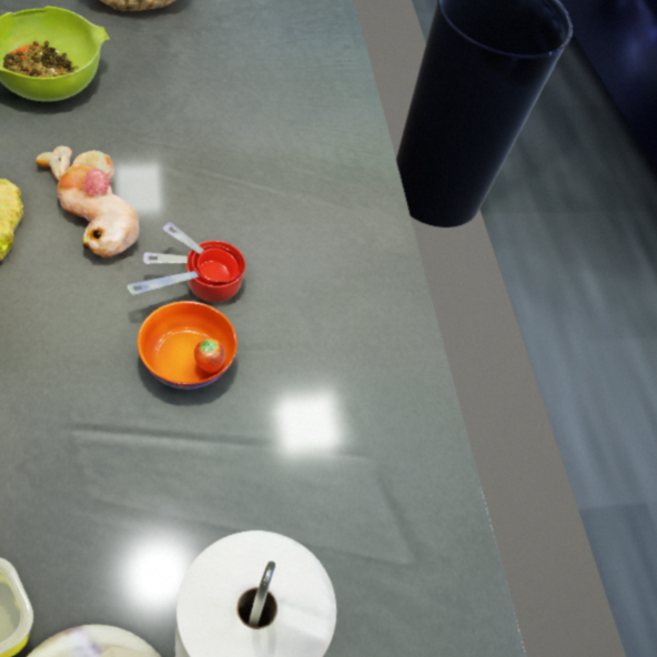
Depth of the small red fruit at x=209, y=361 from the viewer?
1.24 metres
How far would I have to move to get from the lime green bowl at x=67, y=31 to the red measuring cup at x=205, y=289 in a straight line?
0.60 metres
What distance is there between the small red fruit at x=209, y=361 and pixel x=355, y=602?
0.38 metres
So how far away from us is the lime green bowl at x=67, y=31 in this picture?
1.57 metres
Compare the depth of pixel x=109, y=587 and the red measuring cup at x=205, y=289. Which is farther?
the red measuring cup at x=205, y=289
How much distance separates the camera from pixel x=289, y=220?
1.48 metres
